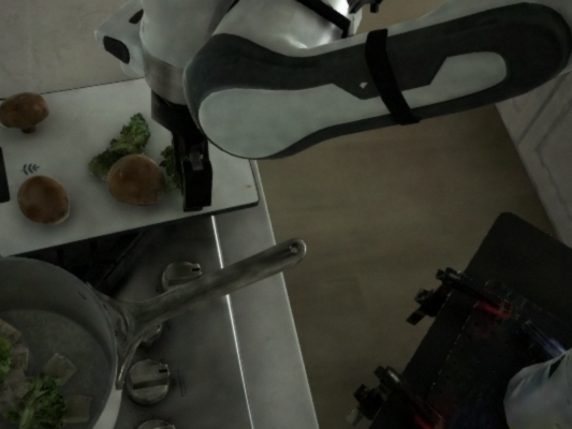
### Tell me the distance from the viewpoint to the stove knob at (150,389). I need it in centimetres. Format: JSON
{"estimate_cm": 68.0}

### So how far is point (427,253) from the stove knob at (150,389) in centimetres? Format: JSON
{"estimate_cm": 139.7}

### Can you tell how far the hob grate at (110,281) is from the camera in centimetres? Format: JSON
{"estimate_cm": 75.0}

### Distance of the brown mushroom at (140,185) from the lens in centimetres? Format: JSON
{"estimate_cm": 73.4}

